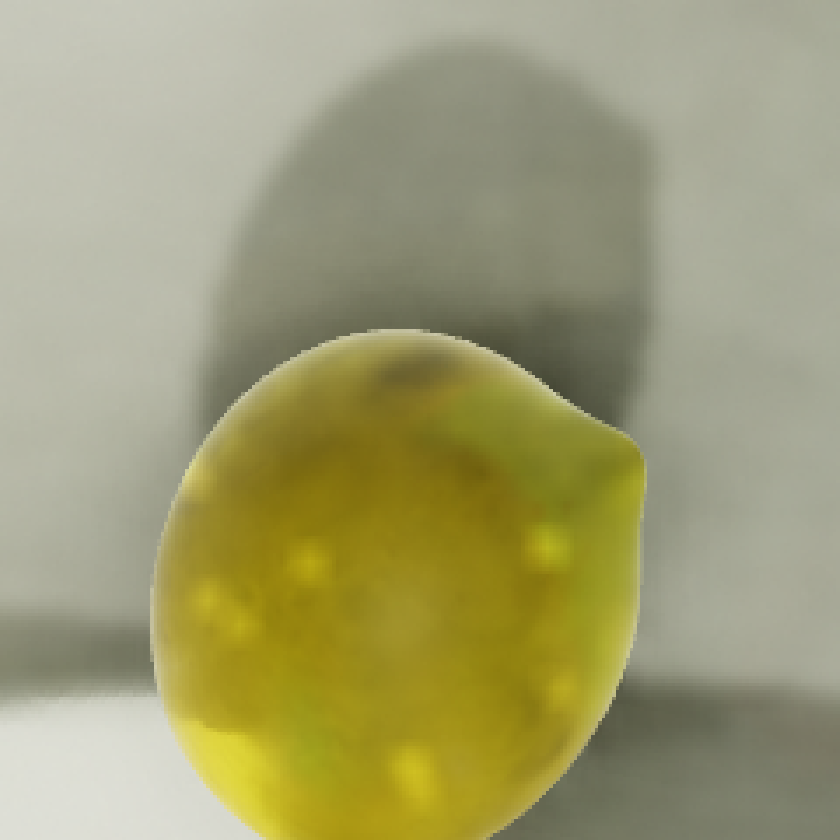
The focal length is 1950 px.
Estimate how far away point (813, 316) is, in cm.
25.1
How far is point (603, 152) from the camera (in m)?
0.242
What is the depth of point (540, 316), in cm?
24.4
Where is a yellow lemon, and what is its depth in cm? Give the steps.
Location: (316, 638)
Edge pixels: (252, 832), (528, 372)
Span in pixels = √((528 - 252)² + (832 - 372)²) = 536 px
True span ≈ 5.7 cm
Depth = focal length · true span / span in pixels = 1950 · 5.7 / 536 = 20.7 cm
